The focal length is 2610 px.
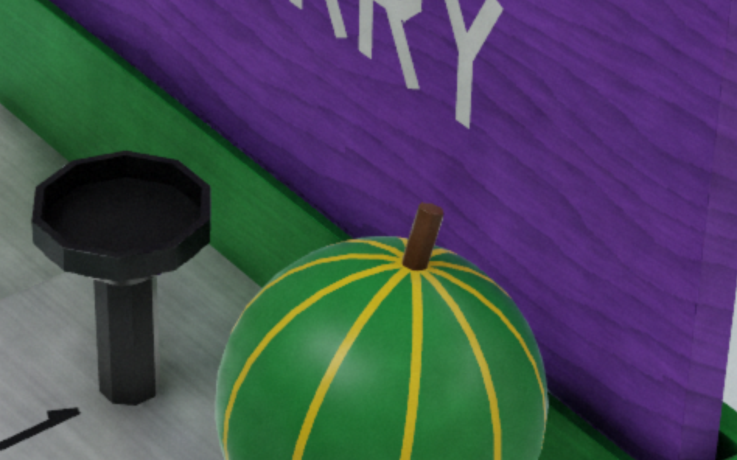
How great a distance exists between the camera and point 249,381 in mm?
303

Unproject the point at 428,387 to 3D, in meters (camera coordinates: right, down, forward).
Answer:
(0.007, 0.018, 0.296)

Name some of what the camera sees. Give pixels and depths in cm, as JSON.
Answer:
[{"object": "gooseberry", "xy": [398, 401], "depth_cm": 29.5}]

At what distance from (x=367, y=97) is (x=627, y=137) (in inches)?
2.12

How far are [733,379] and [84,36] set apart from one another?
0.406 ft

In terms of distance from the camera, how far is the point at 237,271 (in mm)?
392

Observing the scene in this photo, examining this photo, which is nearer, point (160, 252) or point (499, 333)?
point (499, 333)

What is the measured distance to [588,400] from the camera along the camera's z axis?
337mm

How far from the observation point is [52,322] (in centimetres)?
38.2

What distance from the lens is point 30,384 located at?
0.371m

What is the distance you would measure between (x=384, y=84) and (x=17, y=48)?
0.098 meters

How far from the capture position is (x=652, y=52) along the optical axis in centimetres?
30.0

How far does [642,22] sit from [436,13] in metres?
0.041

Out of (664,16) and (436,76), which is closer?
(664,16)

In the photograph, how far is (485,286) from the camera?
1.009ft

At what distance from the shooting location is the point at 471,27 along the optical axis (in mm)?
328

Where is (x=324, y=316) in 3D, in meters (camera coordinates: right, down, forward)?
(-0.005, 0.010, 0.300)
